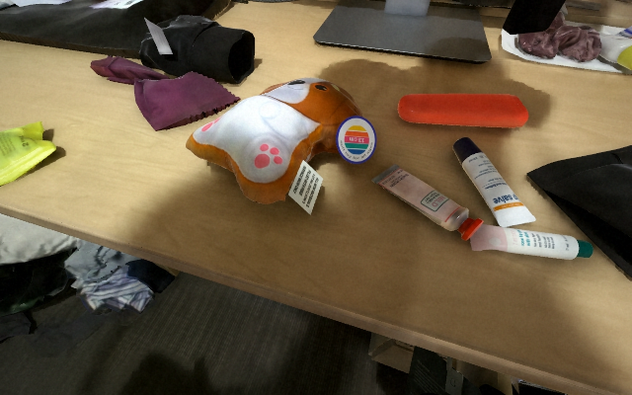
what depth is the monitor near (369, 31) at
39.2 cm.
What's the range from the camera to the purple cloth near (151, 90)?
26.6 cm.
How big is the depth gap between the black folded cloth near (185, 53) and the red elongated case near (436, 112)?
3.7 cm.
